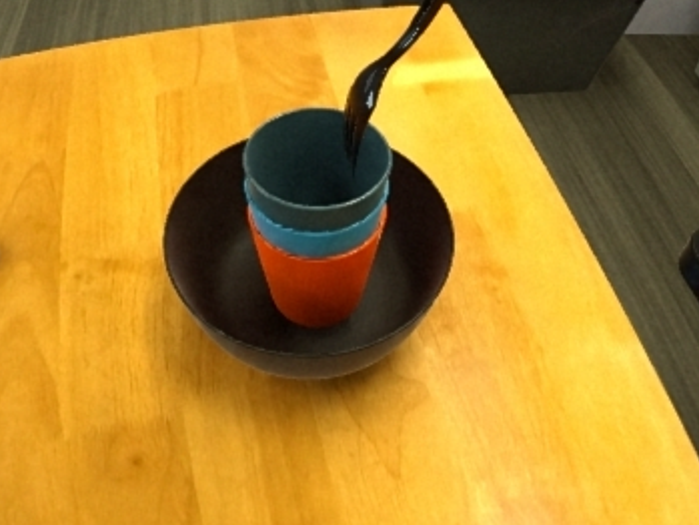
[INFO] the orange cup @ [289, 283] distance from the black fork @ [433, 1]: 175 mm
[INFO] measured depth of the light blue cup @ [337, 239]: 343 mm
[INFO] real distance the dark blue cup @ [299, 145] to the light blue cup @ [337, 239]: 71 mm
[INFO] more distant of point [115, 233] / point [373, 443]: point [115, 233]
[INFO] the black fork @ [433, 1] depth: 274 mm
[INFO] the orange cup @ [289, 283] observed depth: 378 mm
